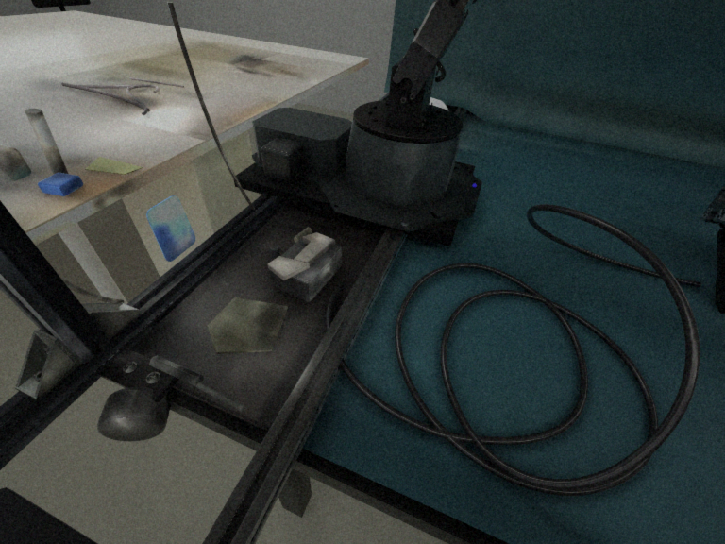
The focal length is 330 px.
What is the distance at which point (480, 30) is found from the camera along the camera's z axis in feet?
2.04

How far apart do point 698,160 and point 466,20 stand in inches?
19.52

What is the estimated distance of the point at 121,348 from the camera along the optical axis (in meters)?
0.25

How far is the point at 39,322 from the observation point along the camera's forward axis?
20.1cm

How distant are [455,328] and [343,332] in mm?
101

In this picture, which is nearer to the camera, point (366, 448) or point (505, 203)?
point (366, 448)

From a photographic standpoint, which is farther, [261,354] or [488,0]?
[488,0]

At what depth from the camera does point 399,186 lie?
1.180 feet

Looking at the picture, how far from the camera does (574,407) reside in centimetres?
24.2

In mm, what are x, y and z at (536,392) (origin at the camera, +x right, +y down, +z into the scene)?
(133, 92, 252)

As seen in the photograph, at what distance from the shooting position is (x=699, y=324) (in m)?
0.31

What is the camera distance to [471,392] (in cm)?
24.8

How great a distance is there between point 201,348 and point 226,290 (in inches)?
2.51

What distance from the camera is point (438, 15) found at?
28.2 cm

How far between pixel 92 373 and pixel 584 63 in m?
0.82

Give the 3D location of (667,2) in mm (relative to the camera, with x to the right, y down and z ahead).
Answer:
(477, -421, 517)

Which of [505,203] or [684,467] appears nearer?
[684,467]
